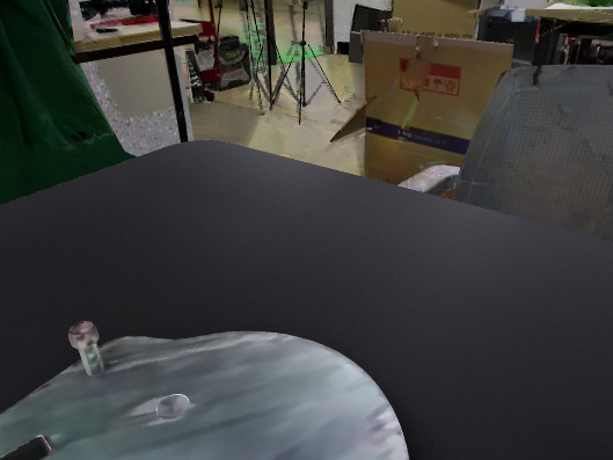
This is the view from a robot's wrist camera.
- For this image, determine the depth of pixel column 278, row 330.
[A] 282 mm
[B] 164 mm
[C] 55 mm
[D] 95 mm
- A
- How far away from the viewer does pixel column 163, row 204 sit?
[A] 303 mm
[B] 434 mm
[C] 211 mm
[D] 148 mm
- B
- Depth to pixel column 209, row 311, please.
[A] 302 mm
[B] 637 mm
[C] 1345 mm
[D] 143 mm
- A
